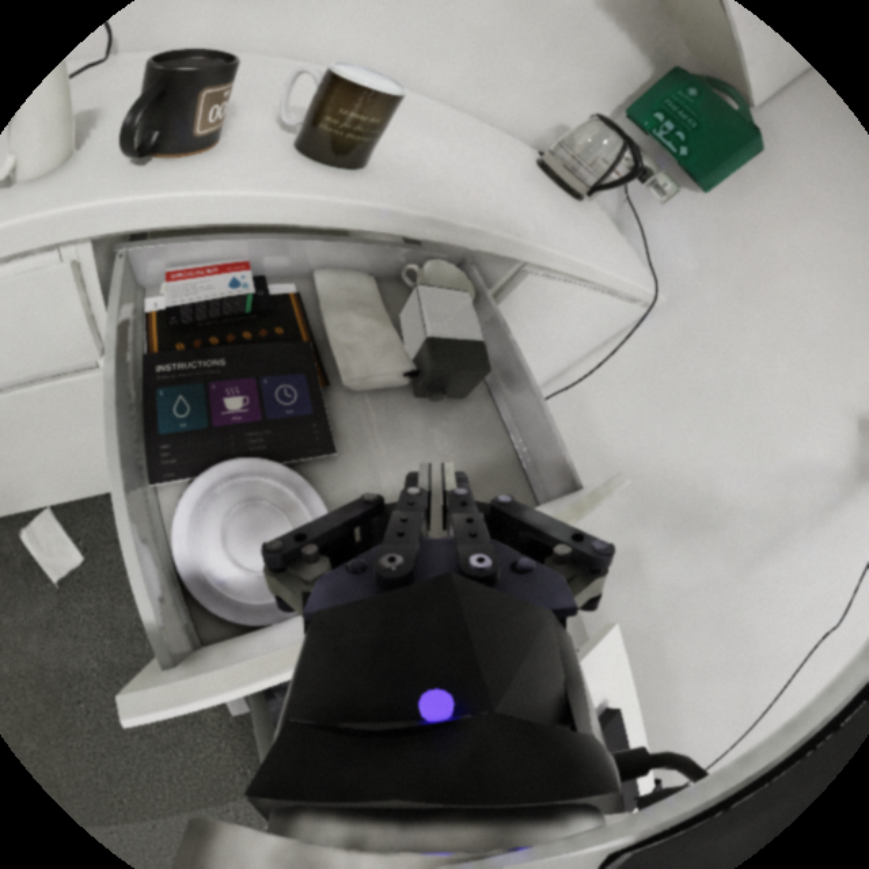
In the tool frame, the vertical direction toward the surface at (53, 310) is up.
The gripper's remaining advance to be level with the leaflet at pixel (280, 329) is 25 centimeters.
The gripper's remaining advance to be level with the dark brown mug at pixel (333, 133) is 14 centimeters.
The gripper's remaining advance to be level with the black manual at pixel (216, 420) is 14 centimeters.
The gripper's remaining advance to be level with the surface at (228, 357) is 18 centimeters.
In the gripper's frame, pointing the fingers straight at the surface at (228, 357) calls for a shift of 23 centimeters to the left and 6 centimeters up.
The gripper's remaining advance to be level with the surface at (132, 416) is 8 centimeters.
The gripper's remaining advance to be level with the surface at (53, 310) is 4 centimeters.
